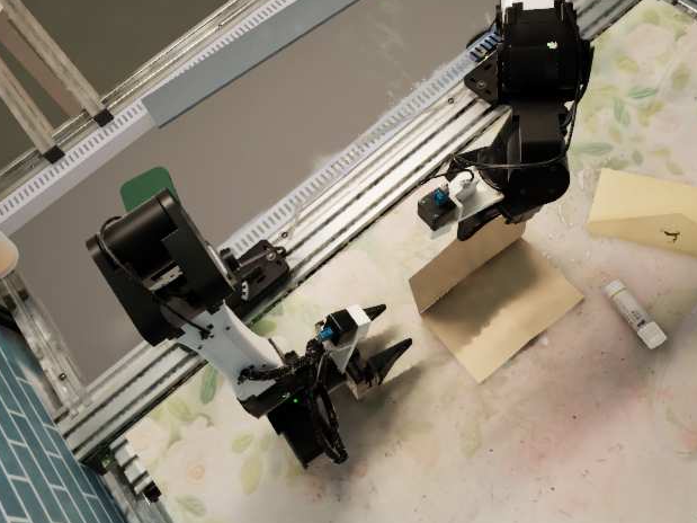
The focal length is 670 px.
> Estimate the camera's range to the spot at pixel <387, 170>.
42.6 in.
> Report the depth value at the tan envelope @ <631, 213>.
37.8 in.
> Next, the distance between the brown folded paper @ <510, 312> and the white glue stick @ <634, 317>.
6.2 in.
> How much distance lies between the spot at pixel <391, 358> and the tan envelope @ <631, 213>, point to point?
15.9 in.
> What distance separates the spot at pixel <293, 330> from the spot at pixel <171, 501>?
11.2 in.
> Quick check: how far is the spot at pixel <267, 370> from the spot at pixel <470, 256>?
13.1 in.
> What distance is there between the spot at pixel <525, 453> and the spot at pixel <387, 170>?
18.9 in.
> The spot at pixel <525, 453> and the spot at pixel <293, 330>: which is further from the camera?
The spot at pixel <293, 330>.
